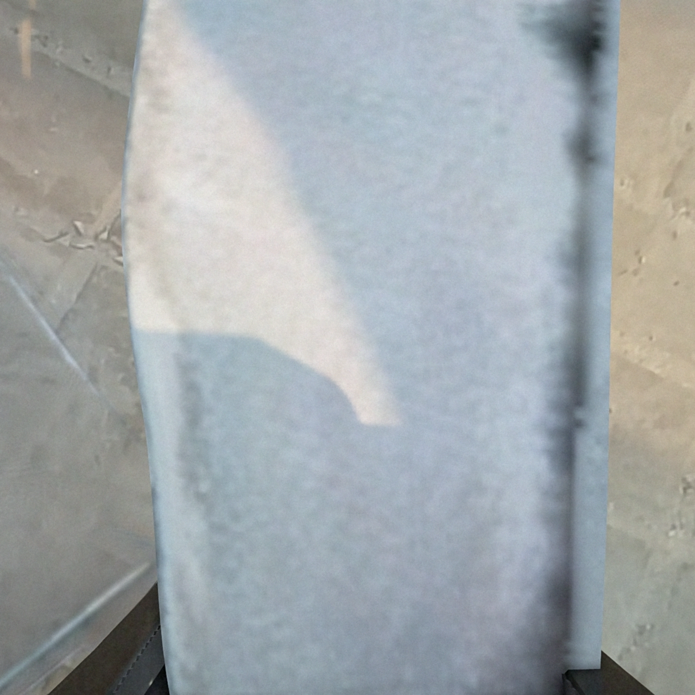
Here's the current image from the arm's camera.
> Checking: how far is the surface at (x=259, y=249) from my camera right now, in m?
Close to 0.064 m.
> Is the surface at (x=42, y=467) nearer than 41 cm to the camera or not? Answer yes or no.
yes
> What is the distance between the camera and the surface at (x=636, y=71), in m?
I'd say 0.305 m.
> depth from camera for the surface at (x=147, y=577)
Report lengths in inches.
It's roughly 9.5 in from the lens.
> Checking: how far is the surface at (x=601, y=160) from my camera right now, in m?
About 0.065 m from the camera.
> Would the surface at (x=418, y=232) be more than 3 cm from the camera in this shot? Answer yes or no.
yes
